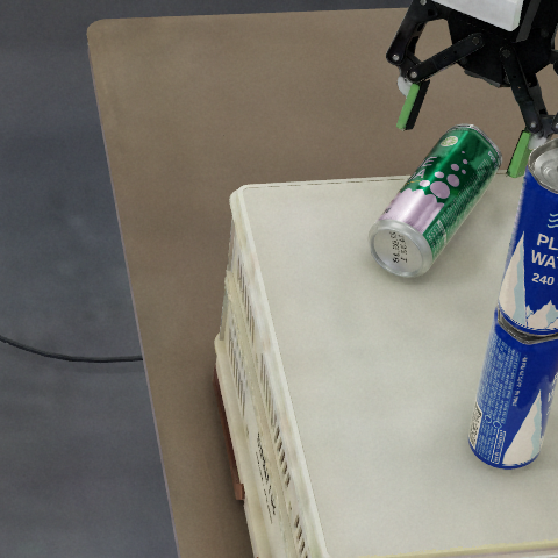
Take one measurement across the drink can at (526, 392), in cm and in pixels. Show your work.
True size ≈ 5.2 cm
Edges: (478, 381), (553, 399)
Apparent size = sqrt((553 - 478)^2 + (399 - 381)^2) = 77 px
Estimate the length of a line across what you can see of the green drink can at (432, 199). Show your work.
True size ≈ 5.2 cm
Edges: (407, 180), (462, 221)
Apparent size = sqrt((462 - 407)^2 + (221 - 180)^2) = 69 px
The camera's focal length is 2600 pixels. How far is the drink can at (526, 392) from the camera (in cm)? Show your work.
Depth = focal length * true size / apparent size = 2600 * 5.2 / 77 = 175.6 cm
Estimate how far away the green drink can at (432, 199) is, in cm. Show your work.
Depth = focal length * true size / apparent size = 2600 * 5.2 / 69 = 195.9 cm
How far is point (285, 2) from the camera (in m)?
3.882
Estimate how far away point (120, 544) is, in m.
3.119
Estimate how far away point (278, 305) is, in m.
1.899
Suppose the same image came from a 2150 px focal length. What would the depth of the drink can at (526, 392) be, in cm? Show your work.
Depth = focal length * true size / apparent size = 2150 * 5.2 / 77 = 145.2 cm
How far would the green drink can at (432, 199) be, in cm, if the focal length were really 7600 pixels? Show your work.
Depth = focal length * true size / apparent size = 7600 * 5.2 / 69 = 572.8 cm
